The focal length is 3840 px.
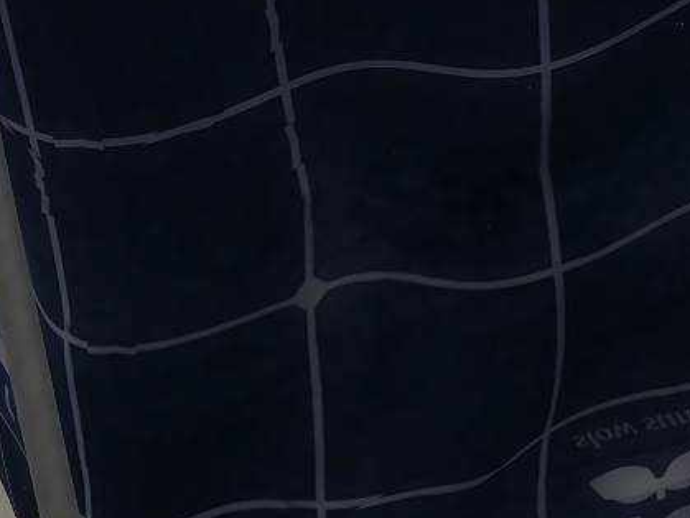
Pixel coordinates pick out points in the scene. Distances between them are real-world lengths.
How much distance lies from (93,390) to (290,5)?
0.27m

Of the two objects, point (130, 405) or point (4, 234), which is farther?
point (130, 405)

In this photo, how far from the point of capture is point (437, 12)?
2097 millimetres

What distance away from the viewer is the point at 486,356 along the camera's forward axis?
2.24 m

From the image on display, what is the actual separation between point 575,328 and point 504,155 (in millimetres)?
149

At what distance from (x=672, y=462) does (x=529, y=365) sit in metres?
0.17

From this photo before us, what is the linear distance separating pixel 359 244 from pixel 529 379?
0.14 meters

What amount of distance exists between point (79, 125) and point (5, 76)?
0.05 m

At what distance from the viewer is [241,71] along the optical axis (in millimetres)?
2102

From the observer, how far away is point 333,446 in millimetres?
2290

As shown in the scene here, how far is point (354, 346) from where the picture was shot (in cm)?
225.9

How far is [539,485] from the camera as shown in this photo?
7.759 ft

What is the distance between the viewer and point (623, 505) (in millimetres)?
2388

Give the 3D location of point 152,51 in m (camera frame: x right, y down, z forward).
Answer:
(-0.104, -0.112, 2.067)

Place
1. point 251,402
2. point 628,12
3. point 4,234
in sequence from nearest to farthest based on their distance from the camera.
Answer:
point 4,234
point 628,12
point 251,402

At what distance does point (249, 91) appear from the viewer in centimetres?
211.2

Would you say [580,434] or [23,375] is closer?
[23,375]

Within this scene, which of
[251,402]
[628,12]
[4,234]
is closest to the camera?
[4,234]

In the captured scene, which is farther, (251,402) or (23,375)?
(251,402)

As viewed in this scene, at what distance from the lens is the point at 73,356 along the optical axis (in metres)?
2.21

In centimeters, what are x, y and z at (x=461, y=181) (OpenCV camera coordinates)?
(6.6, -4.4, 216.8)

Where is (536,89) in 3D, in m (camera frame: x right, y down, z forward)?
(0.106, -0.094, 2.125)

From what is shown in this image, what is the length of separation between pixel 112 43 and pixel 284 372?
0.29 m
